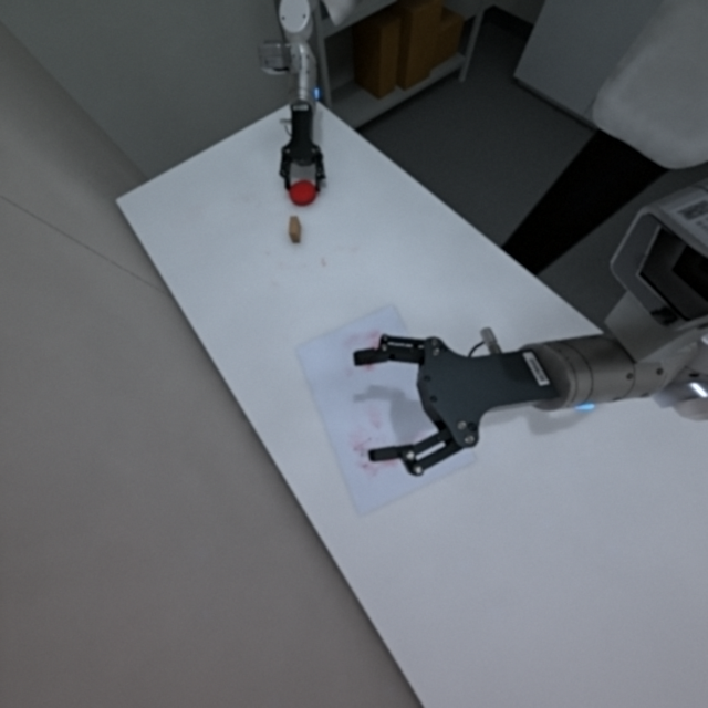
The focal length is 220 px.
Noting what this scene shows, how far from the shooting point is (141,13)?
0.992 m

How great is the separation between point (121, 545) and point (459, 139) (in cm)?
232.4

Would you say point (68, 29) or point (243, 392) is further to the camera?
point (68, 29)

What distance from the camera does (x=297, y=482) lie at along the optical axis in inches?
14.09

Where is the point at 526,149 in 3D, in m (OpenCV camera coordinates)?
(1.156, -1.372, 1.477)

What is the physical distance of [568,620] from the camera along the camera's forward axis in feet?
0.960

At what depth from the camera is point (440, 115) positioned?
1616 mm

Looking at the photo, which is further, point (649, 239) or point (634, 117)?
point (634, 117)

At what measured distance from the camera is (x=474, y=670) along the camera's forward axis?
0.286 m

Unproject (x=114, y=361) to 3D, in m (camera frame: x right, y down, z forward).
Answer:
(-0.268, 0.008, 0.246)

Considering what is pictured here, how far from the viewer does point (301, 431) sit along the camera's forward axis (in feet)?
1.241

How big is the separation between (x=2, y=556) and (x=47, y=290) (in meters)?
0.256

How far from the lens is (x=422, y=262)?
17.74 inches

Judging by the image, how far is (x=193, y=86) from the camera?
4.048ft

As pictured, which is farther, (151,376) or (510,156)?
(510,156)

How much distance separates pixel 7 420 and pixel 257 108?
216.5 centimetres

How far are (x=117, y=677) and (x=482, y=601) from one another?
15.56 inches

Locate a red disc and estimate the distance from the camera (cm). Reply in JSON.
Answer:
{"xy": [303, 188], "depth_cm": 50.6}
